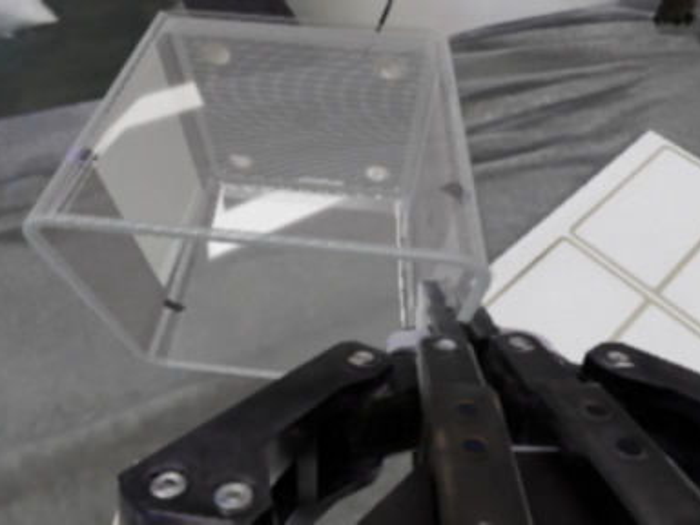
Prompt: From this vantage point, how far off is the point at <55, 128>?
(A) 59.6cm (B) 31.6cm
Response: B

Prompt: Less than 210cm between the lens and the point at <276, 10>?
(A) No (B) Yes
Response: B

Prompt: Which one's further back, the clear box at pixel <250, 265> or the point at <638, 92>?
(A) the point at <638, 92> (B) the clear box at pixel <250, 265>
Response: A

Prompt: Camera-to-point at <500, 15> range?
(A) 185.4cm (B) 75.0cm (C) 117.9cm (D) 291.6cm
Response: B

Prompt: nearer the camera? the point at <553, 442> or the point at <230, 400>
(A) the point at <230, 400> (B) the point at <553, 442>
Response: B

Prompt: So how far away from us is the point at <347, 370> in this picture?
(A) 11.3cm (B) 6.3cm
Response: A

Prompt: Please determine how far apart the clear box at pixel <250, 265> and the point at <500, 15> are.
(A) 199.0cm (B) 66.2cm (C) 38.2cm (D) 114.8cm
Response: B

